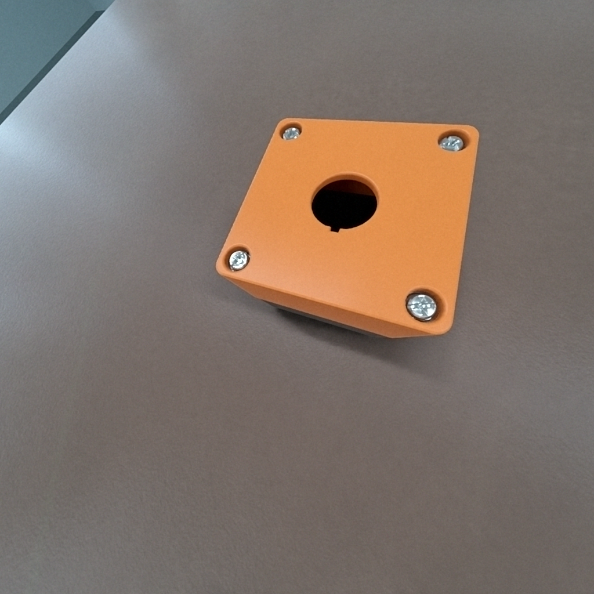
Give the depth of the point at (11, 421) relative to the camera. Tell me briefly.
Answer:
Looks like 12.9 cm.
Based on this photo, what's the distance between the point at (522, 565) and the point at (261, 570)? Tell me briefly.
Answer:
It's about 11.5 cm.
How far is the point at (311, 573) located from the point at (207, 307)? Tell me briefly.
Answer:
15.0 cm or so.
